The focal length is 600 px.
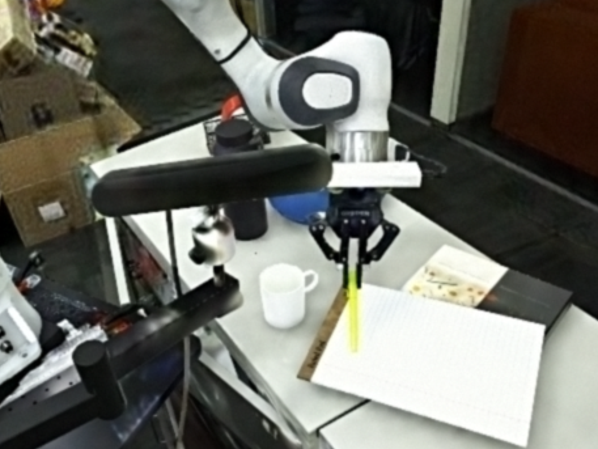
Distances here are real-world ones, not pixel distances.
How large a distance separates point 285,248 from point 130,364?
724mm

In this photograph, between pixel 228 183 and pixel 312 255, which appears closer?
pixel 228 183

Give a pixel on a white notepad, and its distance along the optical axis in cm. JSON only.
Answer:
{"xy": [475, 378], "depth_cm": 84.5}

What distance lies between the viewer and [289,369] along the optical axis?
0.911 meters

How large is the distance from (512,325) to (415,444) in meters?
0.240

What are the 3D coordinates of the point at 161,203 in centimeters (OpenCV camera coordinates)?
(-9.8, -1.5, 42.5)

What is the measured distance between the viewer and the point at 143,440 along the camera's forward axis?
2002 mm

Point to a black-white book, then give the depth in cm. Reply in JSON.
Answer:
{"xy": [487, 289], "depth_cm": 99.3}

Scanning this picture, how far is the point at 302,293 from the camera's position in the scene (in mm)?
960

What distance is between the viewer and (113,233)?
1319mm

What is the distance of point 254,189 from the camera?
425 millimetres

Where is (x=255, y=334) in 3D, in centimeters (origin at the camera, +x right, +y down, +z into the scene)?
(-7.0, 17.9, 97.1)

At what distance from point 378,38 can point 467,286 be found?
412mm

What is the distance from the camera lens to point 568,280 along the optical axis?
2.571 m

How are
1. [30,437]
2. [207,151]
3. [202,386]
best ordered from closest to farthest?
[30,437] < [202,386] < [207,151]

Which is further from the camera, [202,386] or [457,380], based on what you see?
[202,386]

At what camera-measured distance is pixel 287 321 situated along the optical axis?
0.969 metres

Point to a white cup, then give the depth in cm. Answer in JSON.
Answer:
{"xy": [288, 296], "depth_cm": 93.4}

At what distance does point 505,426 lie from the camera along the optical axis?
78.4 centimetres

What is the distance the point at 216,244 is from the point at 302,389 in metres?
0.494
